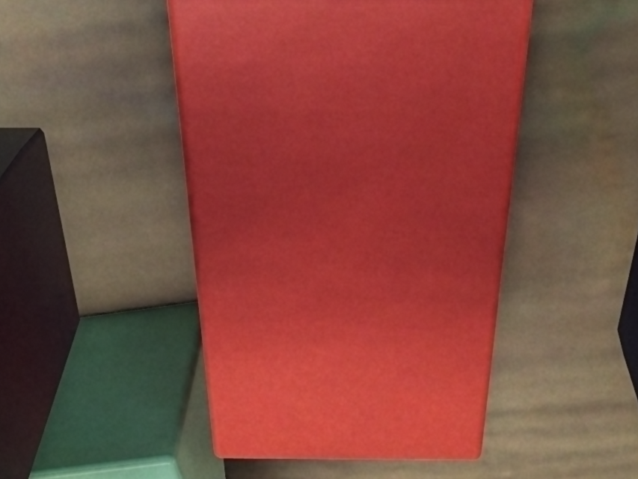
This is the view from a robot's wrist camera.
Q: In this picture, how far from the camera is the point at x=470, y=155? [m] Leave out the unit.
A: 0.082
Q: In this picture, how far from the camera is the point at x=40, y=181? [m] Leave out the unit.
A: 0.078
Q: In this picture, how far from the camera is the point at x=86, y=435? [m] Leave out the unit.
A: 0.108
